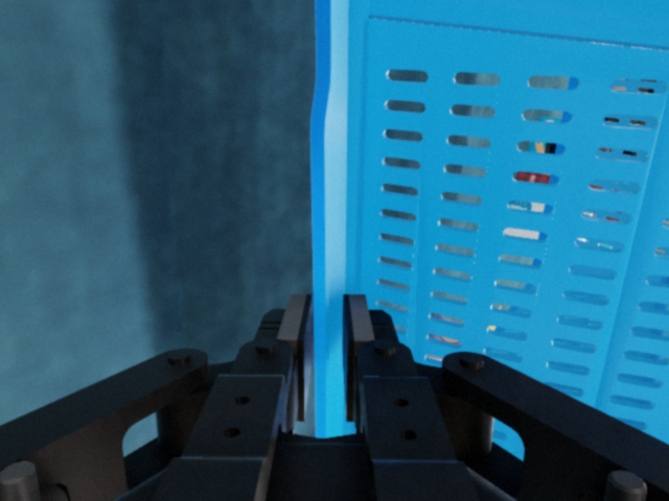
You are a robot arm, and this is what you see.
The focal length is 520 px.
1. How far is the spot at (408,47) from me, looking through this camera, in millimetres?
126
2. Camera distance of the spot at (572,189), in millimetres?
124
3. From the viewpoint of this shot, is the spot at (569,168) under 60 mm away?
no
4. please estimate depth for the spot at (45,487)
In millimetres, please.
83
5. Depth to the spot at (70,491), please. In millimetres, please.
86
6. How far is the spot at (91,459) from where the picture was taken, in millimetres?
89
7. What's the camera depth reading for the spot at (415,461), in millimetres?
68
